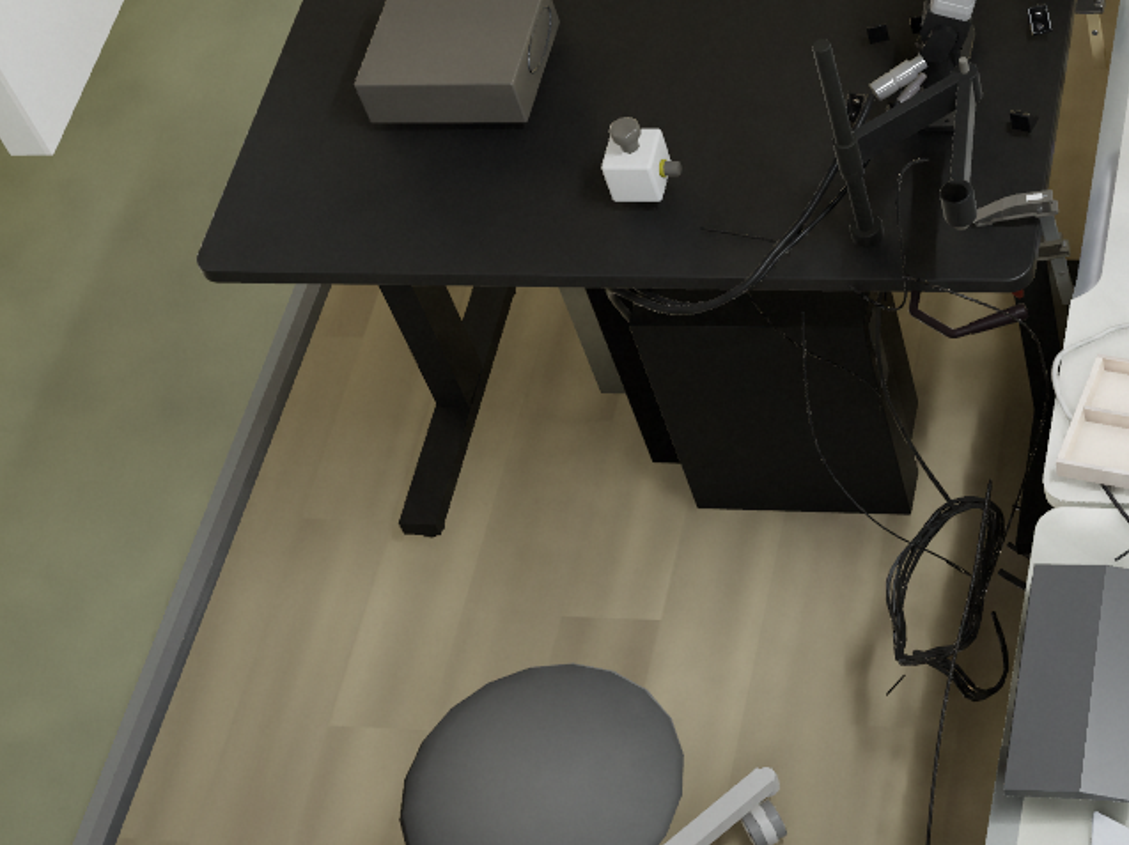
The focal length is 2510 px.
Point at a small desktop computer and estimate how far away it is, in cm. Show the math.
Pixel: (451, 62)
Opposite edges: (367, 52), (548, 52)
Size in the image = 548 − 367 = 181 px
Actual size ≈ 25.8 cm
Depth = focal length × actual size / size in the image = 2510 × 25.8 / 181 = 357.8 cm
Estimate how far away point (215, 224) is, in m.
3.557
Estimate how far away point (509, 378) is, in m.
4.296
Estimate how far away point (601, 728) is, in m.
3.247
